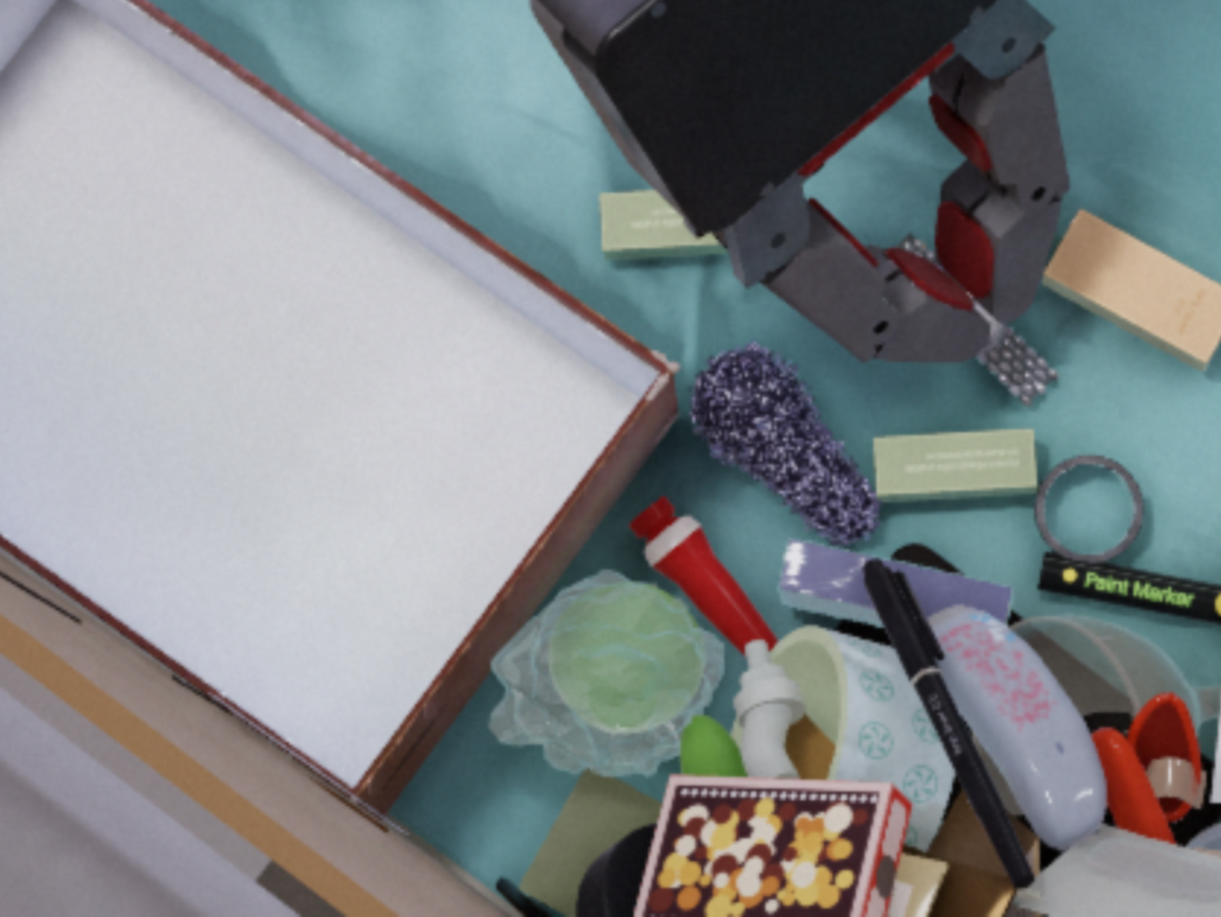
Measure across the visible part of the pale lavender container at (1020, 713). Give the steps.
Physical size: about 9.4 cm
Opposite edges: (952, 605), (1096, 834)
Apparent size = sqrt((1096 - 952)^2 + (834 - 605)^2) = 271 px
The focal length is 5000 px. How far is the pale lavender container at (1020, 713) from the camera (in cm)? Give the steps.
Distance = focal length * physical size / apparent size = 5000 * 9.4 / 271 = 173.4 cm
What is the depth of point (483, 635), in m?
1.709
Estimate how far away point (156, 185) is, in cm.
181.7
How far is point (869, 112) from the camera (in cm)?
162.9
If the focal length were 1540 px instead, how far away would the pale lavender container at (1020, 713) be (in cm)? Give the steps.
Distance = focal length * physical size / apparent size = 1540 * 9.4 / 271 = 53.4 cm
